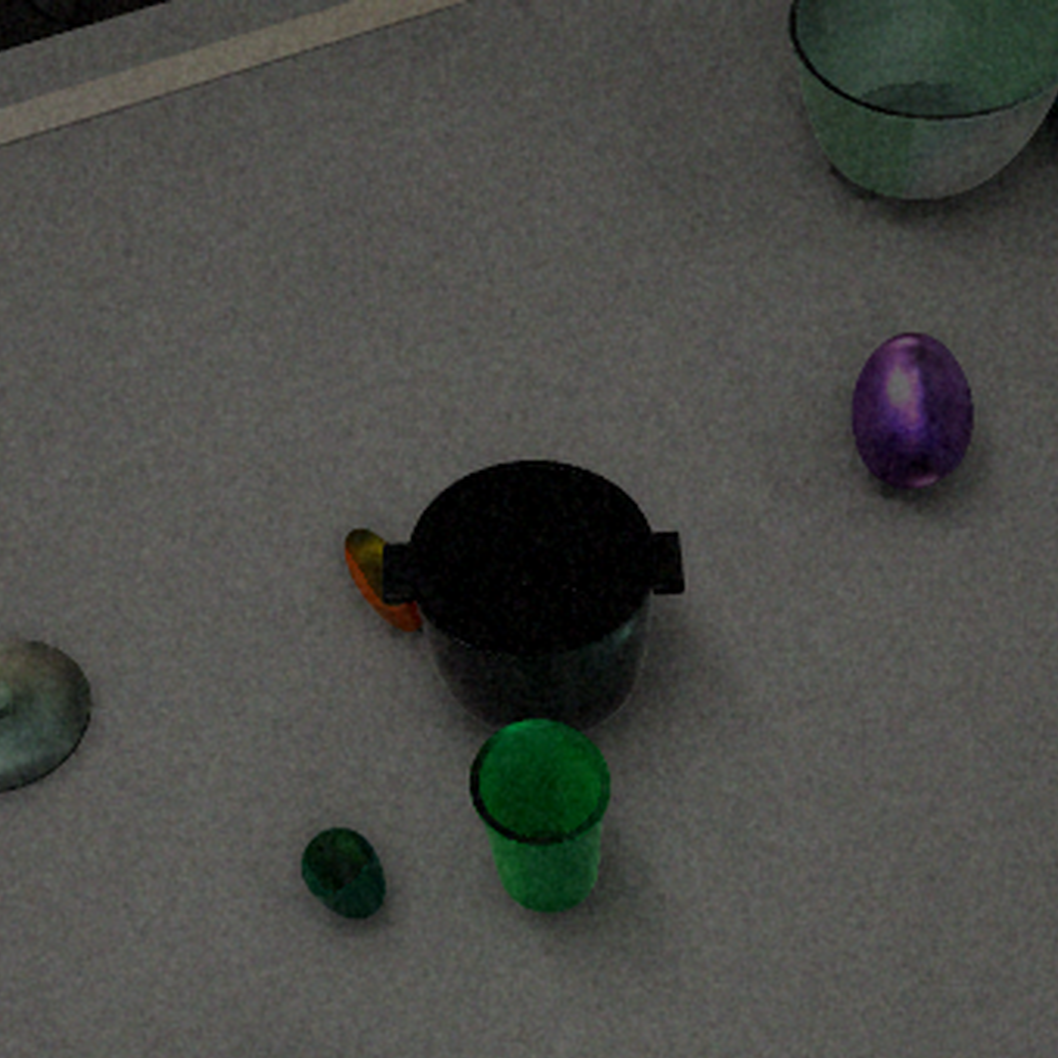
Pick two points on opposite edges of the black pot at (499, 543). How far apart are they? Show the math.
True span ≈ 13.0 cm
Endpoints: (445, 489), (634, 689)
Span in pixels = √((634 - 445)² + (689 - 489)²) = 275 px
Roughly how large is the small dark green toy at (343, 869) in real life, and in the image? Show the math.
True span ≈ 4.1 cm
Endpoints: (343, 827), (343, 917)
Span in pixels = 917 - 827 = 90 px
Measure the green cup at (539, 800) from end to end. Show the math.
True span ≈ 9.0 cm
Endpoints: (539, 719), (539, 911)
Span in pixels = 911 - 719 = 192 px
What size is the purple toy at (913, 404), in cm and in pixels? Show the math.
True span ≈ 7.8 cm
Endpoints: (913, 333), (913, 488)
Span in pixels = 488 - 333 = 155 px
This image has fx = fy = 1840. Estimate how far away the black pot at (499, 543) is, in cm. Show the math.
Distance = focal length × true span / span in pixels = 1840 × 13.0 / 275 = 87.0 cm
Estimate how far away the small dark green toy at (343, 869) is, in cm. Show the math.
Distance = focal length × true span / span in pixels = 1840 × 4.1 / 90 = 83.8 cm
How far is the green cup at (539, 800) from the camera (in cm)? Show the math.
Distance = focal length × true span / span in pixels = 1840 × 9.0 / 192 = 86.2 cm
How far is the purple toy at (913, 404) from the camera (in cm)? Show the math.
Distance = focal length × true span / span in pixels = 1840 × 7.8 / 155 = 92.6 cm
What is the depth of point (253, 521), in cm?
97.4
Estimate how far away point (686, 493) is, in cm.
95.8
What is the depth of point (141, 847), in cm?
87.3
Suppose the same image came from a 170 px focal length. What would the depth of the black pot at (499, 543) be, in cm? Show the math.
Distance = focal length × true span / span in pixels = 170 × 13.0 / 275 = 8.0 cm
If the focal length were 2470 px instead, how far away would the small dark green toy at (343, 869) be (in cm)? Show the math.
Distance = focal length × true span / span in pixels = 2470 × 4.1 / 90 = 112.5 cm
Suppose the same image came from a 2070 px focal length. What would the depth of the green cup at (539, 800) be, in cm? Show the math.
Distance = focal length × true span / span in pixels = 2070 × 9.0 / 192 = 97.0 cm
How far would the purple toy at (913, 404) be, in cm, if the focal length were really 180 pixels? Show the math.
Distance = focal length × true span / span in pixels = 180 × 7.8 / 155 = 9.1 cm
